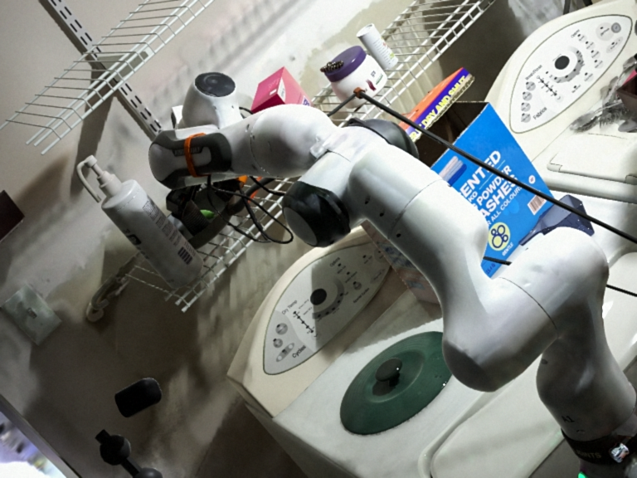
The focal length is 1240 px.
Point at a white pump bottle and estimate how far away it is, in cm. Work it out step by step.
Position in the image: (160, 246)
Edge pixels: (117, 193), (191, 280)
Size in pixels = √((191 − 117)² + (280 − 193)²) = 114 px
Actual size ≈ 21.1 cm
Distance from the camera = focal length × actual size / size in pixels = 1240 × 21.1 / 114 = 229.5 cm
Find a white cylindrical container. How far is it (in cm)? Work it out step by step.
Position in the image: (377, 52)
Edge pixels: (367, 34), (391, 68)
Size in pixels = √((391 − 367)² + (68 − 34)²) = 42 px
Actual size ≈ 8.6 cm
Distance from the camera = focal length × actual size / size in pixels = 1240 × 8.6 / 42 = 253.9 cm
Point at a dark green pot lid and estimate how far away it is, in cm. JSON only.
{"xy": [376, 403], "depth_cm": 214.3}
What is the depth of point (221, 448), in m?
2.679
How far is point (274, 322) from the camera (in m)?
2.382
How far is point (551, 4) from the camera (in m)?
2.956
